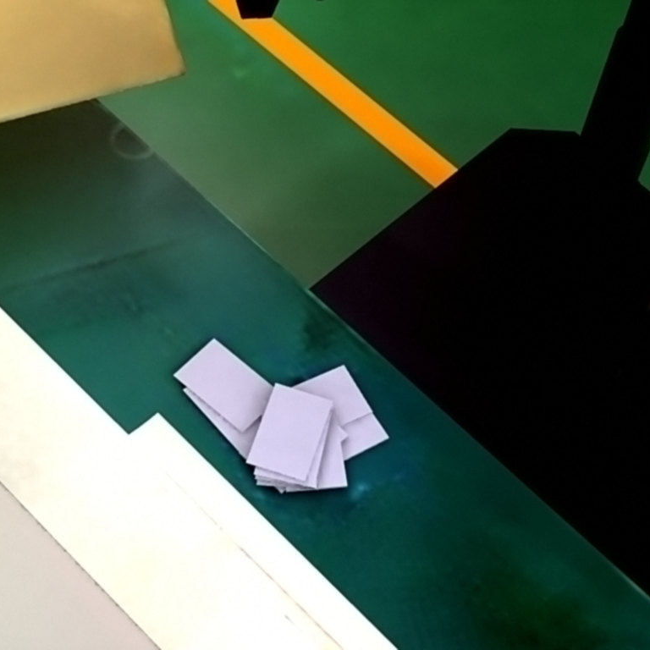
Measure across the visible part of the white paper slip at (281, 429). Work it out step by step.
Physical size ≈ 5.3 cm
Endpoints: (261, 422), (318, 442)
Size in pixels = √((318 − 261)² + (442 − 422)²) = 60 px
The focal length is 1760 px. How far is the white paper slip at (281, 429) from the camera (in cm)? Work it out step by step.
Distance from the camera = focal length × physical size / size in pixels = 1760 × 5.3 / 60 = 155.5 cm
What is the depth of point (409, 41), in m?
2.75
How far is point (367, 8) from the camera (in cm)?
277.7
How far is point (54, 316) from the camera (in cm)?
160.5
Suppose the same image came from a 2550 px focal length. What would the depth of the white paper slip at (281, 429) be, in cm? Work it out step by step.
Distance from the camera = focal length × physical size / size in pixels = 2550 × 5.3 / 60 = 225.2 cm
